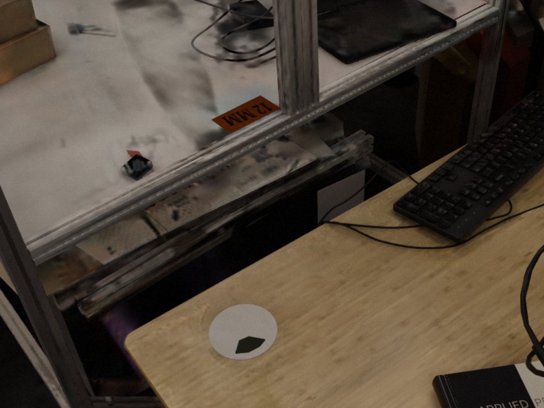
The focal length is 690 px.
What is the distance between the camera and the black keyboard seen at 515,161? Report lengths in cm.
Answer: 114 cm.
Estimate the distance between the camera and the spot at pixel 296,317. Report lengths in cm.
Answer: 95 cm.
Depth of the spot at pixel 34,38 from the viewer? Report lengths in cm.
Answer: 151 cm.
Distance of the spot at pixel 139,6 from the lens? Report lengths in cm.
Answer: 175 cm.
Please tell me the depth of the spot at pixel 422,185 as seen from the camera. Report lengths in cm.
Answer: 111 cm.
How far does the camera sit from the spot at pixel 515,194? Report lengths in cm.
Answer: 111 cm.
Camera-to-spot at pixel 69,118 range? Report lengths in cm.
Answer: 138 cm.
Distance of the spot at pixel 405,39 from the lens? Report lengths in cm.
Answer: 150 cm.
